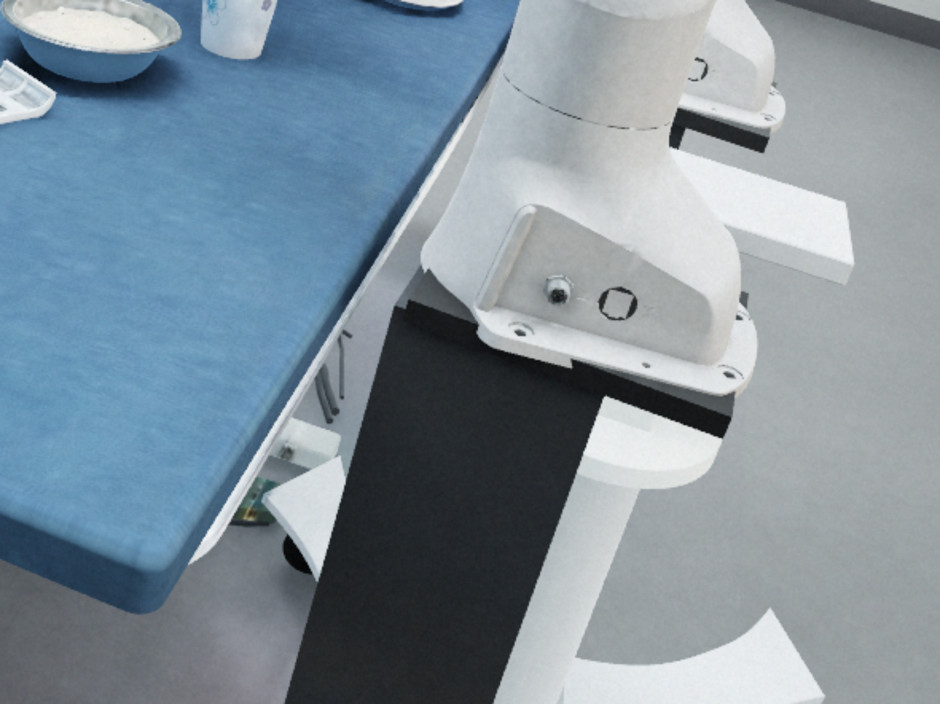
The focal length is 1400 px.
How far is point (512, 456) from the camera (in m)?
0.888
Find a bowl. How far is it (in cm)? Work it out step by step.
Pixel: (96, 61)
Endpoints: (6, 18), (161, 49)
Size in the image = sqrt((161 - 6)**2 + (49 - 18)**2) = 158 px
Real size ~ 11.5 cm
Depth = focal length * real size / size in the image = 1400 * 11.5 / 158 = 101.9 cm
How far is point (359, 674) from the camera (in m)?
0.987
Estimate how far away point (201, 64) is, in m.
1.143
